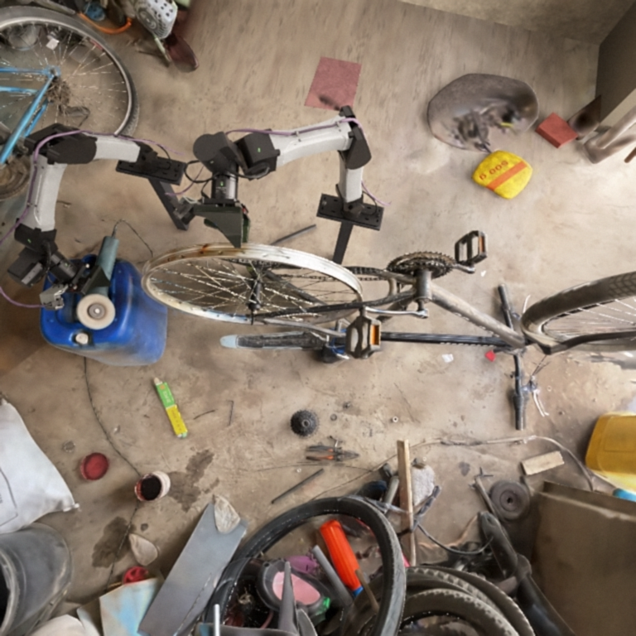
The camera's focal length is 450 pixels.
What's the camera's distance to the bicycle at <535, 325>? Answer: 4.0 feet
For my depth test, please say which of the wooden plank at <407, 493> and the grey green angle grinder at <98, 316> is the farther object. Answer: the wooden plank
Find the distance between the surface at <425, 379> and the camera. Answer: 5.9 feet
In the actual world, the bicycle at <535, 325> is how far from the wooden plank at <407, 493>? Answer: 2.5 feet
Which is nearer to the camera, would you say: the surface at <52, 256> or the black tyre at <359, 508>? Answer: the surface at <52, 256>
